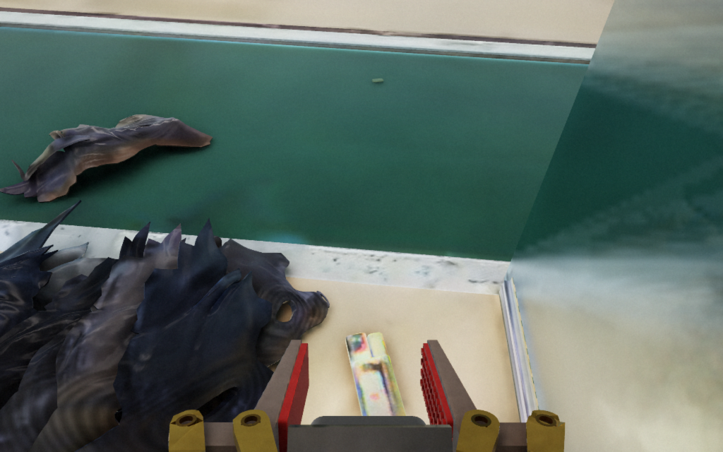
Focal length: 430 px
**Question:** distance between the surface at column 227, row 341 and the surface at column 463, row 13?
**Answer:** 69.7 centimeters.

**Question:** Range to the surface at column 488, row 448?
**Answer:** 11.8 centimeters.

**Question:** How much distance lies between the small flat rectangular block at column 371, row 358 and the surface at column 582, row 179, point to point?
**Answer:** 16.3 centimeters.

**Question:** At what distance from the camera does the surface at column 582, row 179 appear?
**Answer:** 21.3 centimeters.

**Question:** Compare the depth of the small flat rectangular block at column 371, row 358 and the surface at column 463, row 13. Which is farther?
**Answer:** The surface at column 463, row 13.

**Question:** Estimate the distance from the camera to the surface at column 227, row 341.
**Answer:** 24.7 centimeters.

